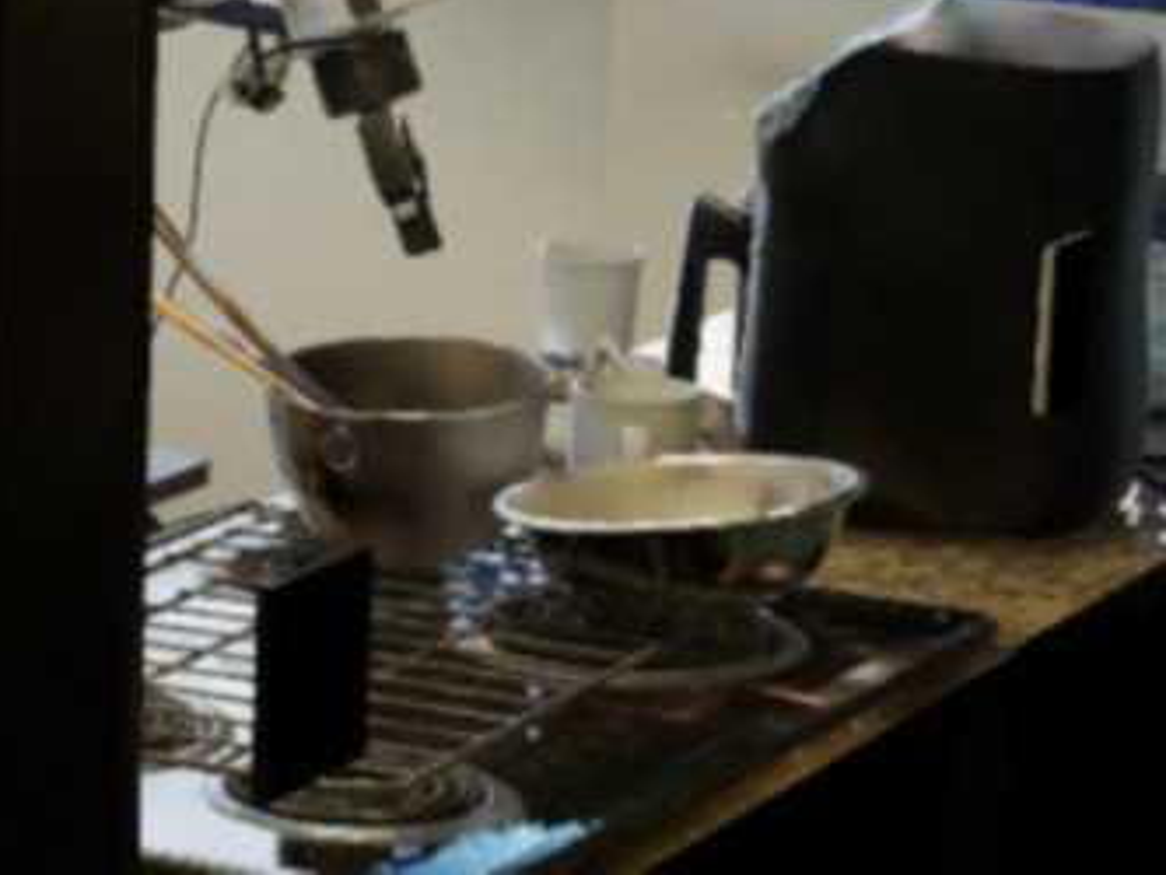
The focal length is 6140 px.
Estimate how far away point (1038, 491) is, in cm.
433.8
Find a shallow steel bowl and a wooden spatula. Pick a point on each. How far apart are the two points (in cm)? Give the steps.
Shallow steel bowl: pixel (590, 537), depth ≈ 390.5 cm
Wooden spatula: pixel (180, 246), depth ≈ 414.5 cm
Difference in the image plane ≈ 32.4 cm
Depth difference = 414.5 - 390.5 = 24.0 cm
Straight-line distance = √(difference in the image plane² + depth difference²) = √(32.4² + 24.0²) = 40.3 cm
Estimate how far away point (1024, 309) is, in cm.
431.0
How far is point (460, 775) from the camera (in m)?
3.663
